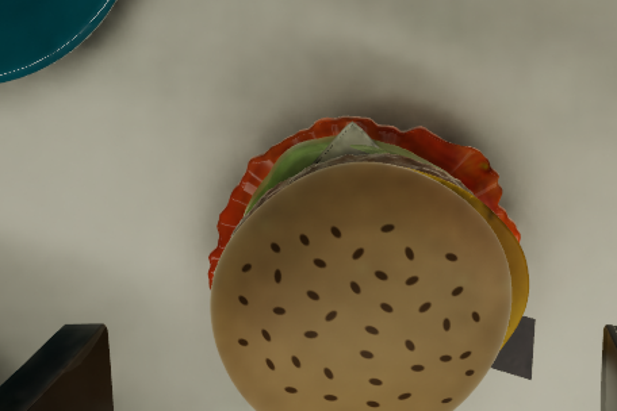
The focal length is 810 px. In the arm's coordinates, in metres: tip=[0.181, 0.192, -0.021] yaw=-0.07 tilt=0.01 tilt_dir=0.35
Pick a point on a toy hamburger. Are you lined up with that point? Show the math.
Toy hamburger: at (406, 302)
Spot straight below the gripper: (365, 319)
Gap right in the image ≈ 0.009 m
Gap up in the image ≈ 0.004 m
Image right, in the arm's axes = (cos(yaw), sin(yaw)) = (cos(-0.07), sin(-0.07)) = (0.998, -0.070)
Image up, in the arm's axes = (-sin(yaw), cos(yaw)) = (0.070, 0.998)
Move = gap right · image right + gap up · image up = 0.009 · (0.998, -0.070) + 0.004 · (0.070, 0.998) = (0.009, 0.003) m
Goal = tip + move = (0.181, 0.192) + (0.009, 0.003) = (0.190, 0.195) m
Length of the move = √(0.009² + 0.003²) = 0.009 m
Lined up (within 0.02 m)? 0.009 < 0.02, so yes
